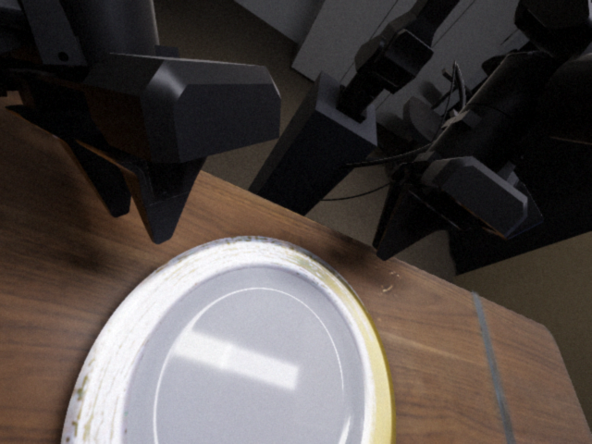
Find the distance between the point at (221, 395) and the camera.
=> about 8.1 inches
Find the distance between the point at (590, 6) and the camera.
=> about 6.8 inches
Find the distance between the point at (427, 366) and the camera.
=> about 12.6 inches
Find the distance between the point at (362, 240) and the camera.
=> about 65.8 inches
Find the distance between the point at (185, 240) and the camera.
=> about 9.9 inches
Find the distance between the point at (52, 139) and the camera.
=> about 9.3 inches
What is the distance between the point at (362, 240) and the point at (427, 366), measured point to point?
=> about 54.2 inches
